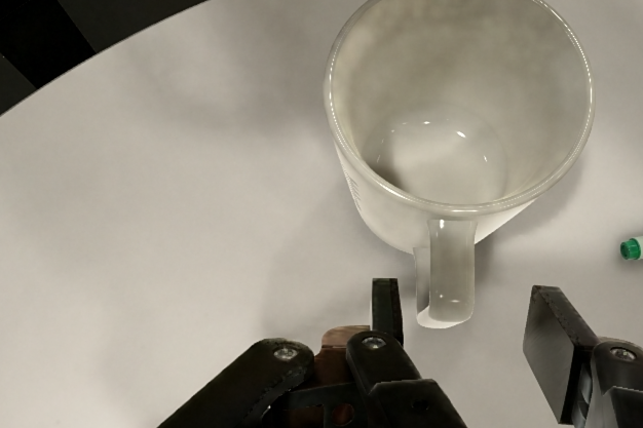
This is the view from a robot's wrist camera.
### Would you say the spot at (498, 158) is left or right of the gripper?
right

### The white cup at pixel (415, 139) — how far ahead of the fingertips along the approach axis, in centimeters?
13.4 centimeters

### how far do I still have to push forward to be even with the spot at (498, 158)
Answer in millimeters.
122 millimeters

